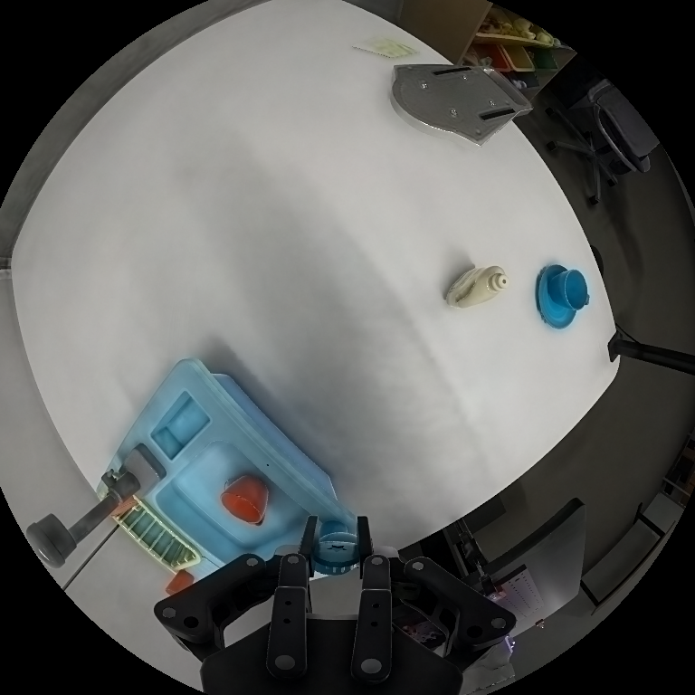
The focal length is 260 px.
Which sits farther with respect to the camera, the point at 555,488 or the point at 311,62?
the point at 555,488

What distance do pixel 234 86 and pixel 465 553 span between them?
0.88 metres

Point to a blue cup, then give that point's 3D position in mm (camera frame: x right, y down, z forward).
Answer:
(571, 287), at (342, -92, 281)

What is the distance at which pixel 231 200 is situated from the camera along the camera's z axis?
0.914 ft

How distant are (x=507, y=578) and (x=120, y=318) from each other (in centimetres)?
76.8

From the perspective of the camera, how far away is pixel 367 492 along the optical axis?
34.1cm

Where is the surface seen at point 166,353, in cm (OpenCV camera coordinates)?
(-25.9, 0.8, 30.7)

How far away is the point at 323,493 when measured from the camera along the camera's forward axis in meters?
0.24

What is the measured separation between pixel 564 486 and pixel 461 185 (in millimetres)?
1955

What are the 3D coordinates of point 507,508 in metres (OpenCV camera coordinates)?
(0.956, 0.962, 1.125)

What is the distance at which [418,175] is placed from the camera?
0.28m

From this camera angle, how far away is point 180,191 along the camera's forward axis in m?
0.27

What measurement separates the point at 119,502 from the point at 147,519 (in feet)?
0.68

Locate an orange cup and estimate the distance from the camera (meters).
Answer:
(252, 500), 0.250 meters

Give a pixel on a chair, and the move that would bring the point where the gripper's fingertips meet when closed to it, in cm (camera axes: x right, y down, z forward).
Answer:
(593,200), offset (142.8, -96.3, 68.9)

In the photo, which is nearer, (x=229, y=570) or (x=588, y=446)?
(x=229, y=570)

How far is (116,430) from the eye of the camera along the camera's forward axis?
326 millimetres

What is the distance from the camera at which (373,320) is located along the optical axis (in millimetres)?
305

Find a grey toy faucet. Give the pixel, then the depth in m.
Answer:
(148, 475), 0.212 m

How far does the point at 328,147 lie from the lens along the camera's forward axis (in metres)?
0.27

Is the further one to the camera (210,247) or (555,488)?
(555,488)

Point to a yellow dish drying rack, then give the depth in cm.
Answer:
(153, 512), 23.3 cm
